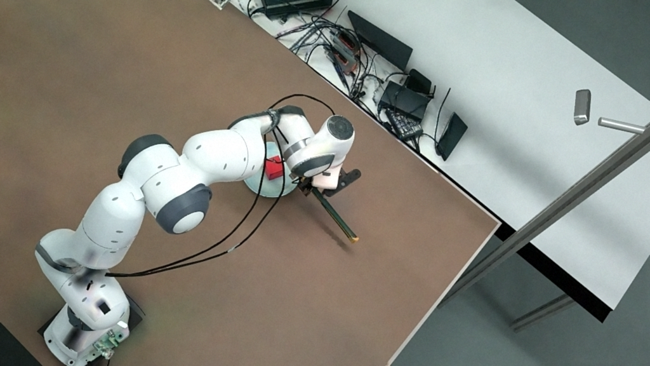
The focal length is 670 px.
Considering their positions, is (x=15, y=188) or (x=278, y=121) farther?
(x=15, y=188)

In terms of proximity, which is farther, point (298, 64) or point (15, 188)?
point (298, 64)

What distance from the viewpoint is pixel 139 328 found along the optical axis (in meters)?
1.820

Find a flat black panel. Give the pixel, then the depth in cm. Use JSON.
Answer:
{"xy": [380, 47], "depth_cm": 228.8}

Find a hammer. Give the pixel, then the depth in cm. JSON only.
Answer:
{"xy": [350, 232], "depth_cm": 190.7}

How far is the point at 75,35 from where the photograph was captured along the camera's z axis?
2.148 metres

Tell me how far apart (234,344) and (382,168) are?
70.4 centimetres

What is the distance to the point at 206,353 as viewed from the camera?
1818 mm

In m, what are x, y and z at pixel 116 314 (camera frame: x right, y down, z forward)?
(-0.448, 0.282, 1.446)

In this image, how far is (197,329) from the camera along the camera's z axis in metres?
1.840

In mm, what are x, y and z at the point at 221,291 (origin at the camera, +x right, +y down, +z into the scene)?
(-290, 304, 1891)

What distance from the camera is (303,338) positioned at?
187.2 cm

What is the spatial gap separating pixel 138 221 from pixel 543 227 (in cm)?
109.6

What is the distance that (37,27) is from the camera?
7.020ft

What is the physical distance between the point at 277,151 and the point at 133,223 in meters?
0.813

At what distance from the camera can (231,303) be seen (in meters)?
1.882

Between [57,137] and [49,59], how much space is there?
276 mm

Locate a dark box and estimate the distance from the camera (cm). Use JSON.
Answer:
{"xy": [404, 126], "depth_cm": 217.1}

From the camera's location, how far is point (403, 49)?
7.544ft

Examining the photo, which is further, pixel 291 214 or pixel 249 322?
pixel 291 214
